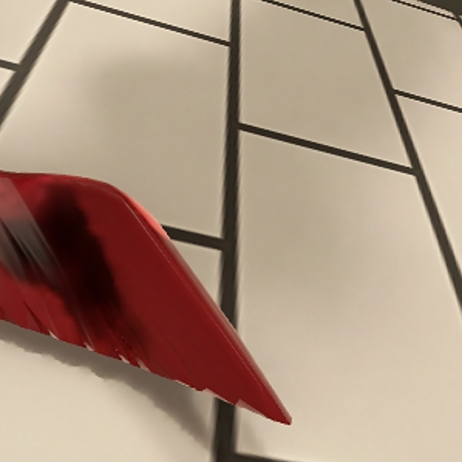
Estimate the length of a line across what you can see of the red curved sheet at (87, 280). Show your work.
Real span: about 3.1 cm
Opposite edges: (65, 341), (121, 190)
Apparent span = sqrt((121 - 65)^2 + (341 - 190)^2) = 161 px
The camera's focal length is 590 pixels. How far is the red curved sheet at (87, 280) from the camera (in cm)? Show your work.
Depth = focal length * real span / apparent span = 590 * 3.1 / 161 = 11.4 cm
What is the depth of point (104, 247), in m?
0.12
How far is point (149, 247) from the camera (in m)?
0.11
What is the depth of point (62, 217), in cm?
12.1
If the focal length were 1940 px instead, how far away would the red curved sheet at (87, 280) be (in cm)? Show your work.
Depth = focal length * real span / apparent span = 1940 * 3.1 / 161 = 37.4 cm
